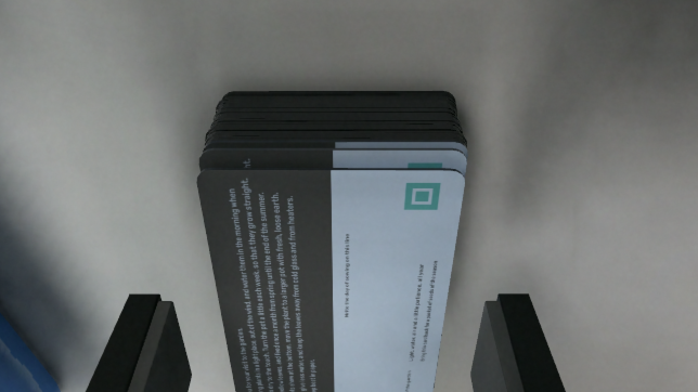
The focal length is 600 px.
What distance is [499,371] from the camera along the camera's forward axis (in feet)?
0.386

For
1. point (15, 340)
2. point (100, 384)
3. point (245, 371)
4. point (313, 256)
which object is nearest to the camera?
point (100, 384)

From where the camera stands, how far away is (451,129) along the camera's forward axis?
12.4cm

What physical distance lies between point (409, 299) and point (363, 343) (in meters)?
0.019

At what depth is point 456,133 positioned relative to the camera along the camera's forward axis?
123 millimetres

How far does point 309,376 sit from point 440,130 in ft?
0.252

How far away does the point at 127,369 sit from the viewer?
0.114 metres

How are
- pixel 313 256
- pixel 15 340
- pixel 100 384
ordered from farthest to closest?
pixel 15 340, pixel 313 256, pixel 100 384

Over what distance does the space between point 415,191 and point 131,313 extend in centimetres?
6.5

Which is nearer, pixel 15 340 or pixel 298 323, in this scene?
pixel 298 323

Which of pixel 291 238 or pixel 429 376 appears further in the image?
pixel 429 376

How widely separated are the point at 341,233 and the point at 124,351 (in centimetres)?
5.0

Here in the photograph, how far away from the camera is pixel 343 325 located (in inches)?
5.78

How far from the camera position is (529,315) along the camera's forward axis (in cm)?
12.5

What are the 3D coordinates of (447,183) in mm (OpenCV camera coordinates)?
(20, -3, 121)

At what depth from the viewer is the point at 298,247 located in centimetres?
13.1

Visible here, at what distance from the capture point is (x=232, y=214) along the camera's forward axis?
0.411ft

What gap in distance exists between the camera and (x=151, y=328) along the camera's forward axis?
0.405 feet

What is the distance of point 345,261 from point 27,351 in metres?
0.121

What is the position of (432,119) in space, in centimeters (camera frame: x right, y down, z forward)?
(1.8, -1.6, 12.7)

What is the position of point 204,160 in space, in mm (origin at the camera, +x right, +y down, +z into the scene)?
(-29, -7, 120)

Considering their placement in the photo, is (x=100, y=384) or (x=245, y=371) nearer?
(x=100, y=384)
